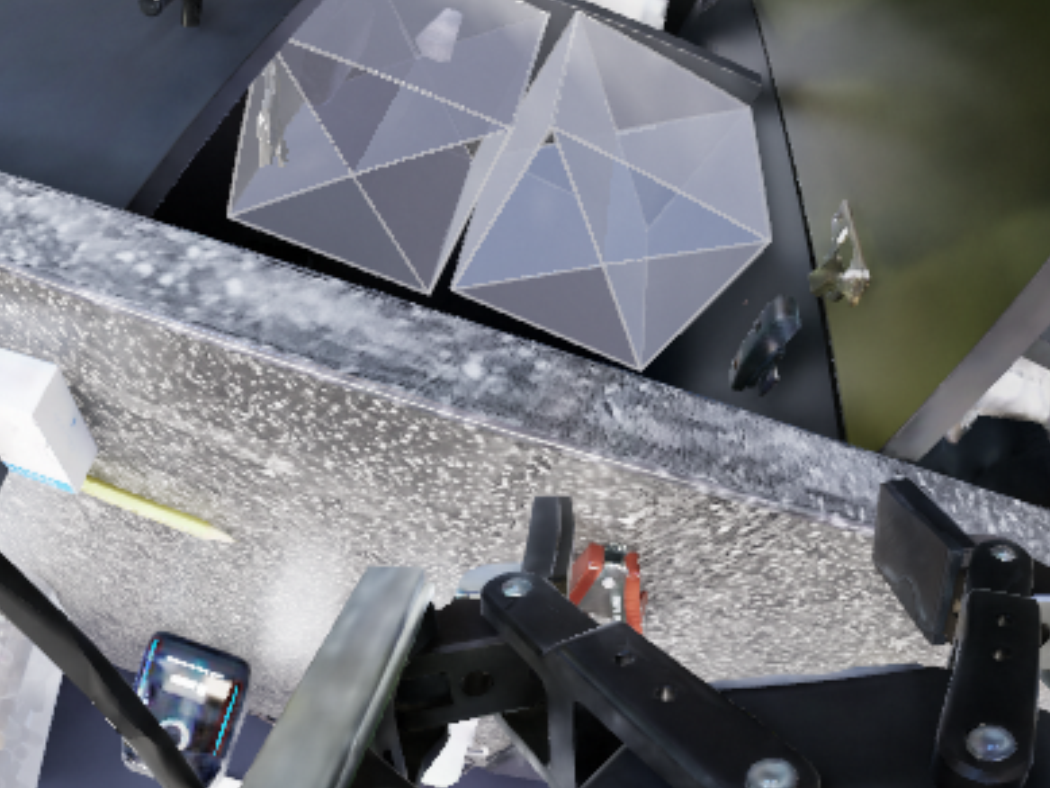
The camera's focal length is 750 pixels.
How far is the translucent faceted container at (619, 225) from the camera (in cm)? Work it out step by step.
Physical size ~ 21.0 cm
Edge pixels: (564, 337), (694, 75)
Size in pixels = sqrt((694 - 564)**2 + (337 - 75)**2) = 292 px
Distance from the camera = focal length * physical size / size in pixels = 750 * 21.0 / 292 = 53.9 cm
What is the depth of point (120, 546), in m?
0.333
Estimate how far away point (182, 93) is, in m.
0.260
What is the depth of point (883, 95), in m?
0.316
